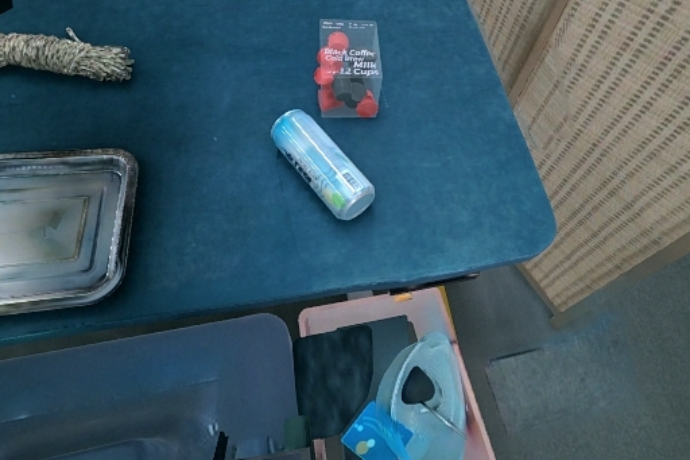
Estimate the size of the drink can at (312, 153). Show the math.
Physical span ≈ 15.4 cm
Opposite edges: (280, 117), (363, 211)
Span in the image = √((363 - 280)² + (211 - 117)²) = 125 px
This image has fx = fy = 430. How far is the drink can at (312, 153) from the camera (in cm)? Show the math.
Distance from the camera = focal length × physical span / span in the image = 430 × 15.4 / 125 = 53.0 cm
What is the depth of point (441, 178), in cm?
58.2
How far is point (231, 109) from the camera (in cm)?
58.4
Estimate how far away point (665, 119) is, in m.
0.734
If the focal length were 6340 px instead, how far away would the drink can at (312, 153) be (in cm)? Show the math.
Distance from the camera = focal length × physical span / span in the image = 6340 × 15.4 / 125 = 781.1 cm
